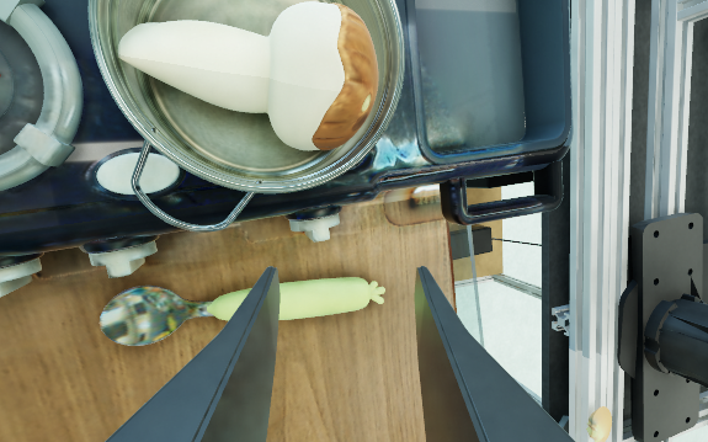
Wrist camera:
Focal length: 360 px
distance point (229, 230) and the spoon at (131, 308)
Measure in millimeters.
=> 63
If you measured from the camera, would the spoon at (131, 308) or point (435, 312) be closer?
=> point (435, 312)
Next, the distance between point (502, 415) and point (447, 294). Measure in millimeters.
=> 195
